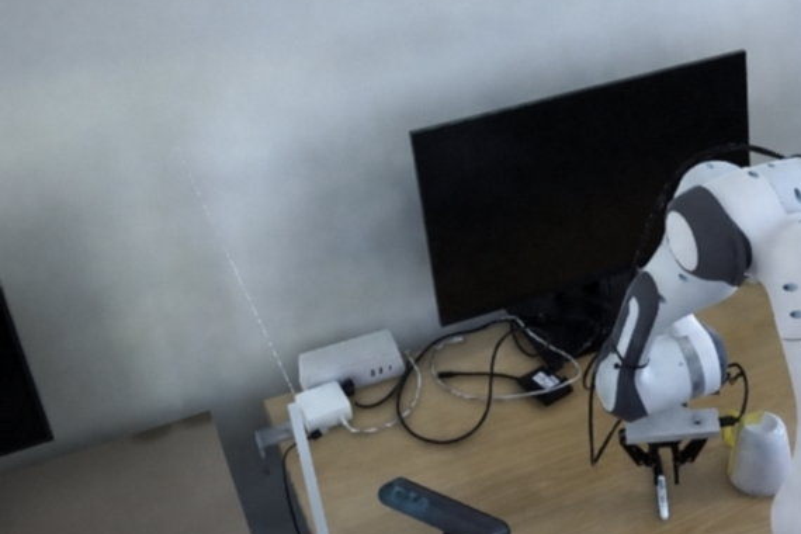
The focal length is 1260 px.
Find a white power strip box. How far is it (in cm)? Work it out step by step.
Pixel: (366, 366)
Edge pixels: (301, 382), (398, 353)
Span in pixels = sqrt((398 - 301)**2 + (382 - 353)**2) = 101 px
Actual span ~ 17.9 cm
Depth = focal length * actual span / span in pixels = 1260 * 17.9 / 101 = 223.3 cm
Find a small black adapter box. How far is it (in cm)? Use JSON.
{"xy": [538, 381], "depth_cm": 219.9}
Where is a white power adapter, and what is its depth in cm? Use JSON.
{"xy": [325, 401], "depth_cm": 217.9}
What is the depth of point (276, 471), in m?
2.408
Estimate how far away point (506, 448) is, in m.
2.079
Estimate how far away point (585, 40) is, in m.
2.284
